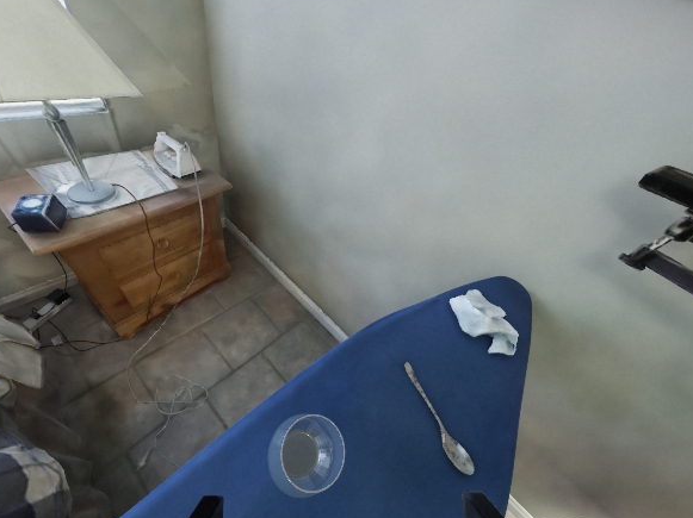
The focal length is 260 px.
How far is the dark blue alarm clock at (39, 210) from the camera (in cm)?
77.3
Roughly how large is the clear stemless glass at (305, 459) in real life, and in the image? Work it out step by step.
True span ≈ 10.1 cm
Edges: (305, 414), (305, 497)
Apparent span = 497 − 414 = 83 px
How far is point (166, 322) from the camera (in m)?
1.348
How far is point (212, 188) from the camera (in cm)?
107.7
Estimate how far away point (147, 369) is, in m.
1.192
